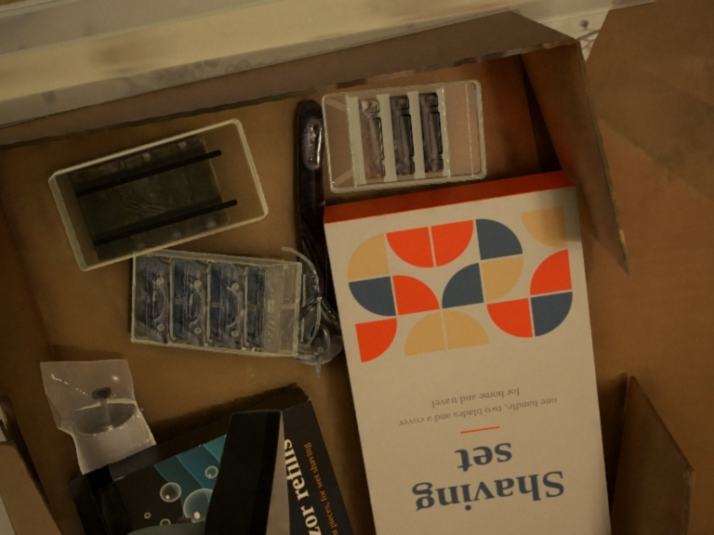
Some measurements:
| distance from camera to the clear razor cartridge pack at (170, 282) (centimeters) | 50.3 |
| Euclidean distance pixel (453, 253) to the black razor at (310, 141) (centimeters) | 8.2 |
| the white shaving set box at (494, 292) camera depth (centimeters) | 48.5 |
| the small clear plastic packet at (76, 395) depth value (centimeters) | 50.0 |
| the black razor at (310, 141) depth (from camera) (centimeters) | 49.7 |
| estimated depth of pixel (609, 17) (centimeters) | 49.9 |
